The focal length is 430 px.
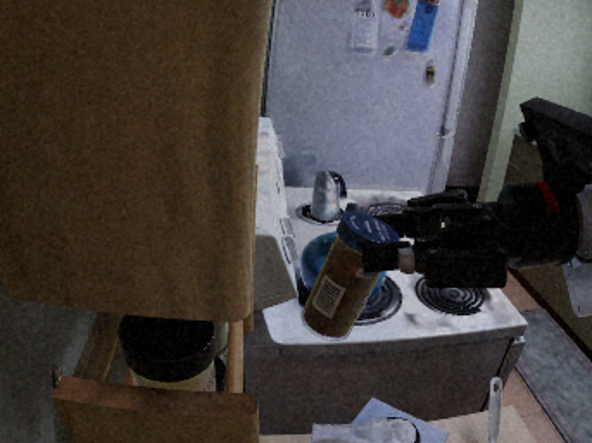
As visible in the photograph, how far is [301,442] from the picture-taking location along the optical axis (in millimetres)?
617

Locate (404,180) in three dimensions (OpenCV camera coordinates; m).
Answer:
(0.407, -0.153, 1.586)

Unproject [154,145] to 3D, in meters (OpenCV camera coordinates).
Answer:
(-0.042, -0.021, 0.123)

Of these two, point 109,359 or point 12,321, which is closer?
point 12,321

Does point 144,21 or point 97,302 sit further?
point 97,302

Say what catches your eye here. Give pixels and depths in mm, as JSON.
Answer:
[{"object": "steel coffee pot", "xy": [323, 197], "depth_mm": 1251}, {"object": "spice bottle", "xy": [330, 316], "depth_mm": 358}]

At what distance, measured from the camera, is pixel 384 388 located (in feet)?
2.97

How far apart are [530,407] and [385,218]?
1.88 meters

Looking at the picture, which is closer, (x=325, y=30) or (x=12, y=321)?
(x=12, y=321)

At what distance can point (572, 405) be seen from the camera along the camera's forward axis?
5.398 feet

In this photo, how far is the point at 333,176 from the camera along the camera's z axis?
124.2 centimetres

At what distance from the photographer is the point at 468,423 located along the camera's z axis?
0.64 metres

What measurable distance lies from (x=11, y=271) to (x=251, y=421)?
0.12 metres

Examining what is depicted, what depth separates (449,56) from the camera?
1.38m

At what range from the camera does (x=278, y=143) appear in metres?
1.27

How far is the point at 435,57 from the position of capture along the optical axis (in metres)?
1.38

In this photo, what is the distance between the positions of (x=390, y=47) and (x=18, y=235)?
1419 mm

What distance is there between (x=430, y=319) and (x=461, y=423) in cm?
28.5
